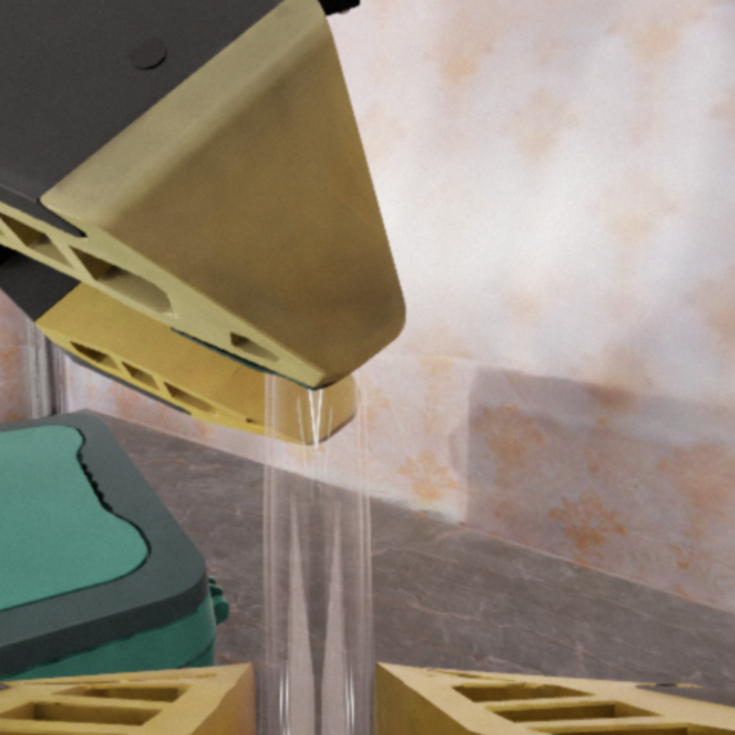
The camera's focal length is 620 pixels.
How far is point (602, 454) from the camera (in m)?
0.496
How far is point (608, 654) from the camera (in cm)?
40.3
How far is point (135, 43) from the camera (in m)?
0.065
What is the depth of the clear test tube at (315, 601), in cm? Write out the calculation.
Actual size ~ 1.4 cm
Edges: (261, 601), (371, 601)
Size in pixels = 371 - 261 = 110 px
Depth = focal length * actual size / size in pixels = 620 * 1.4 / 110 = 7.9 cm
